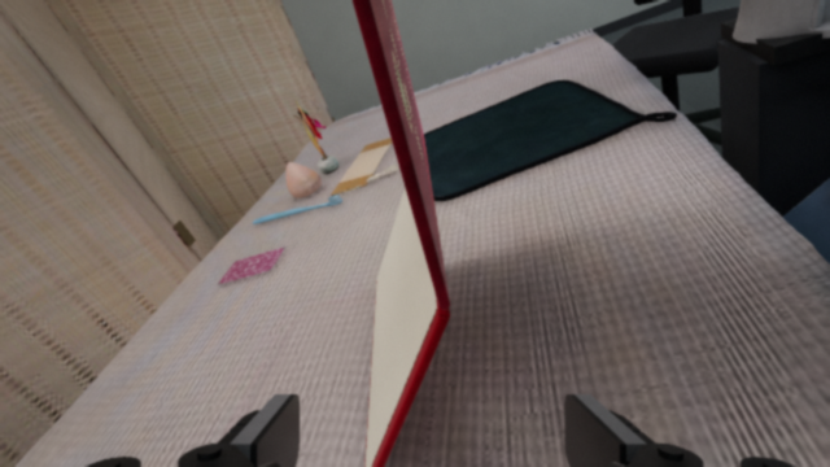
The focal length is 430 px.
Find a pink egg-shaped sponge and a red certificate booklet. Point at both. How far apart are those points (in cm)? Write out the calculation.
Pink egg-shaped sponge: pixel (302, 179), depth ≈ 78.3 cm
Red certificate booklet: pixel (411, 262), depth ≈ 28.0 cm
Difference in the image plane ≈ 23.1 cm
Depth difference = 78.3 - 28.0 = 50.3 cm
Distance = √(difference in the image plane² + depth difference²) = √(23.1² + 50.3²) = 55.4 cm
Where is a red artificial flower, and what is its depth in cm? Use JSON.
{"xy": [317, 145], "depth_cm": 84.2}
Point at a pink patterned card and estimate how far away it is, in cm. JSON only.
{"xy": [252, 266], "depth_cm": 63.0}
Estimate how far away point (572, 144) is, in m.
0.556
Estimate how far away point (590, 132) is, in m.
0.563
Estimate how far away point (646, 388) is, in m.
0.265
